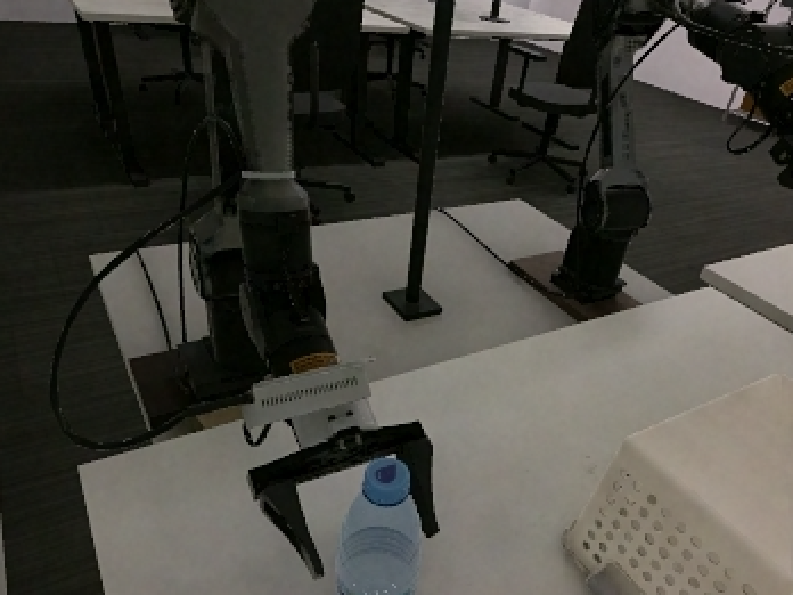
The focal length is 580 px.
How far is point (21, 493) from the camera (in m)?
1.385
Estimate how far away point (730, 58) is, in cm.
64.5
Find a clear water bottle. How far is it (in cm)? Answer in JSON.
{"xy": [368, 525], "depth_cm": 38.9}
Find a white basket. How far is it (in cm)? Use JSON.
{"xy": [716, 452], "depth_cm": 46.8}
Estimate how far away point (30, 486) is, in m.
1.404
